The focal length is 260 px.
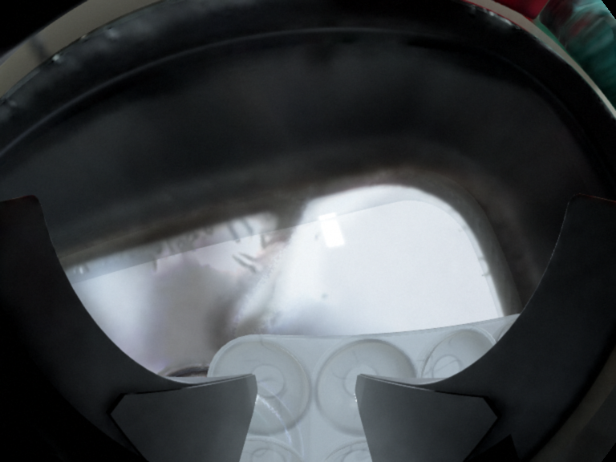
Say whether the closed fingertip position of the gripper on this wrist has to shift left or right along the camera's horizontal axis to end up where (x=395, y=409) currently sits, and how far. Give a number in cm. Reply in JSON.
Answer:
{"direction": "right", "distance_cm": 2.5}

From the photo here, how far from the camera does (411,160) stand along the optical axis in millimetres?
162

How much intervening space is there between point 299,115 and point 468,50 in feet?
0.31

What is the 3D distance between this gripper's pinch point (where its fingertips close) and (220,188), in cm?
11.3

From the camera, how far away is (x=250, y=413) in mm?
88

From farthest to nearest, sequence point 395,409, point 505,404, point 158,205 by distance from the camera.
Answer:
point 158,205
point 395,409
point 505,404

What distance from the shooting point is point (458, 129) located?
0.14 metres

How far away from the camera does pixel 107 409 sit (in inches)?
0.87

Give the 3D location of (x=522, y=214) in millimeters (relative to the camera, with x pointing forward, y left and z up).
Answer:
(131, -144, 11)

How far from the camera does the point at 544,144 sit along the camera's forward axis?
101 mm

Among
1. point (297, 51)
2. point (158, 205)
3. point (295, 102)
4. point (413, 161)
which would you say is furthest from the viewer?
point (413, 161)

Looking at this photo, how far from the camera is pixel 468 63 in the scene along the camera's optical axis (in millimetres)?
97

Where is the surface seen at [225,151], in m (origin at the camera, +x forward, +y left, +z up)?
(0.121, 0.042, 0.040)

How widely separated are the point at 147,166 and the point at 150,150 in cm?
1.2

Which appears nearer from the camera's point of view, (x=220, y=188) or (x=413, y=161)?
(x=220, y=188)

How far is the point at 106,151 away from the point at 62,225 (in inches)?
3.14

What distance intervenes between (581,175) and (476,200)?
0.08 metres

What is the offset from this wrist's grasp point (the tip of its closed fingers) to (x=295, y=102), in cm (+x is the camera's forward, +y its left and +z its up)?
(0.2, 0.5, 12.9)

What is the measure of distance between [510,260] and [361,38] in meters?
0.17

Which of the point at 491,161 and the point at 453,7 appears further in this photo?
the point at 491,161

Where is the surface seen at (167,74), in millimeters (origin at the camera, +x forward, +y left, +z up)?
(73, 52, 58)

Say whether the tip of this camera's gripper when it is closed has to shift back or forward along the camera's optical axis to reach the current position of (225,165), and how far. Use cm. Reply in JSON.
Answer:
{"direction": "forward", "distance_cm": 2.5}

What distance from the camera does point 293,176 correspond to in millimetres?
150

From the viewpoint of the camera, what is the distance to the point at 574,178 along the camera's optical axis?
86mm

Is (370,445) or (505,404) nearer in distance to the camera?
(505,404)

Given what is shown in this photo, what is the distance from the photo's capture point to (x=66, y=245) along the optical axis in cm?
12.7
